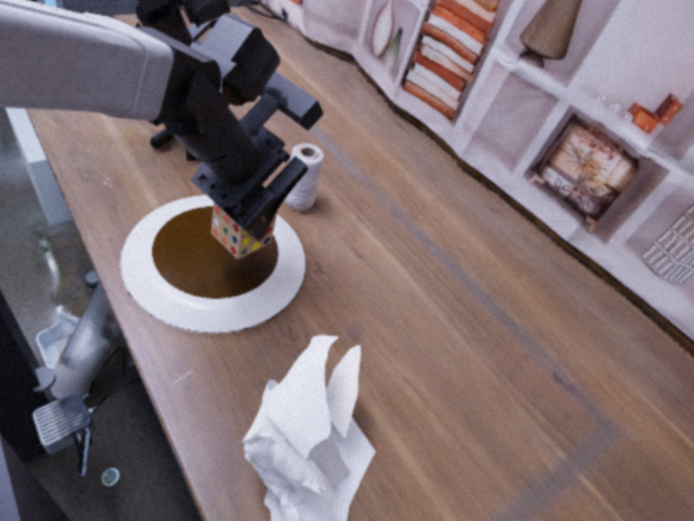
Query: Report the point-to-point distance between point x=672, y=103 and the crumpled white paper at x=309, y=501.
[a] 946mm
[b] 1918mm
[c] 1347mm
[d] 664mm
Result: d
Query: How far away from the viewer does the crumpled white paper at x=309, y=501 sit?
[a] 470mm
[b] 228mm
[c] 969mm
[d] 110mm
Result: a
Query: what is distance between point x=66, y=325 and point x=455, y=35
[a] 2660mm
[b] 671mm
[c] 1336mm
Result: c
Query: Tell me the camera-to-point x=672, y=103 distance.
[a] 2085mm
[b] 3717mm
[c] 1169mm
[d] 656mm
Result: d
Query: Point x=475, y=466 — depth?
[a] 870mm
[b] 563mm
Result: b
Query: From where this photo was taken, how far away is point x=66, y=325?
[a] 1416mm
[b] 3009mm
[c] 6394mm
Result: a
